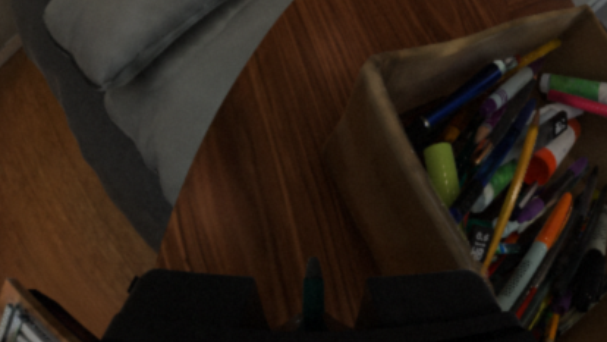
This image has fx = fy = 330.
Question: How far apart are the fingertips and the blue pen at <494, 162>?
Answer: ~0.13 meters

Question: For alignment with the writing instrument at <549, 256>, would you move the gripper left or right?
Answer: Right

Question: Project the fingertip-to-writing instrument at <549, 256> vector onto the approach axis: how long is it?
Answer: ~0.03 meters

